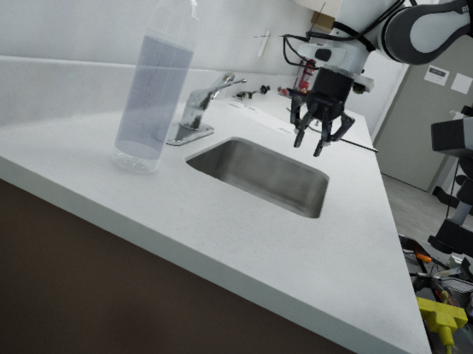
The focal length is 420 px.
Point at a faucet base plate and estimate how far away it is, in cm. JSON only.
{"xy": [175, 135], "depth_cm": 83.7}
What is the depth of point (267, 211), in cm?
66.8
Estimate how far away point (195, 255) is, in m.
0.476
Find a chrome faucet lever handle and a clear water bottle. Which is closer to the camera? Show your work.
Chrome faucet lever handle: pixel (204, 98), depth: about 88.3 cm
Clear water bottle: pixel (164, 50), depth: about 56.6 cm
Depths: 56.6 < 88.3
Closer to the camera: clear water bottle
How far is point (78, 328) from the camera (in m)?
0.550
